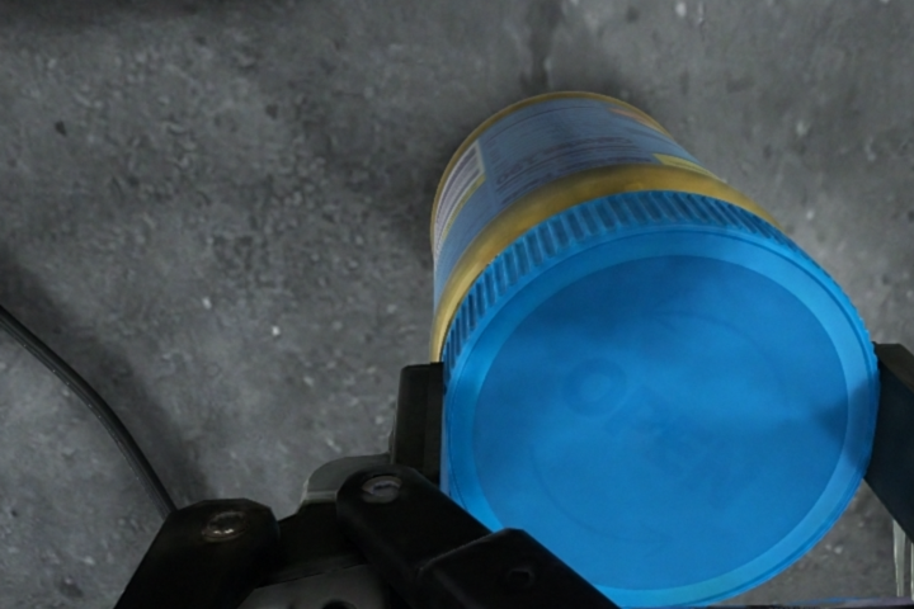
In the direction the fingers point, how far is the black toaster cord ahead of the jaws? 0.100 m.
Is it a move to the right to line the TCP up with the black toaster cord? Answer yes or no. No.
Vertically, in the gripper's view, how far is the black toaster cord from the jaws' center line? 0.084 m down.
